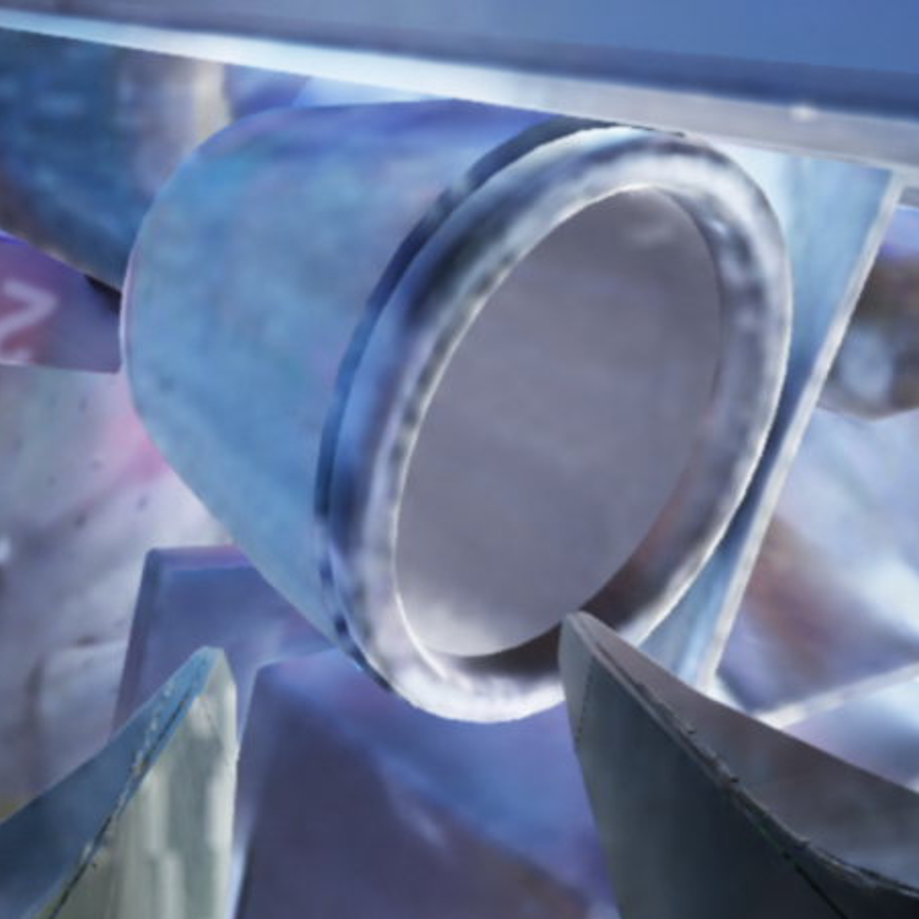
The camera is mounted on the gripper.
(1) Tell me the distance from the viewpoint to the cup seen at 502,355.
(A) 5.2 inches
(B) 10.7 inches
Solution: (B)
(2) What advance is still needed to bring the fingertips level with the surface at 127,357?
(A) 7.0 inches
(B) 12.2 inches
(C) 2.3 inches
(D) 4.0 inches
Solution: (D)
(3) The cup seen at 502,355, left of the hand or right of it?
(A) left
(B) right
Solution: (B)
(4) aim check on the surface at 127,357, tolerance 1 inch
(A) No
(B) Yes
Solution: (A)
(5) Estimate the left/right move needed to align the gripper with the surface at 267,492.
Solution: 0.7 inches left.
(6) Suppose you drive the end effector forward by 4 inches. Would you still come up short of the surface at 267,492?
(A) Yes
(B) No
Solution: (B)
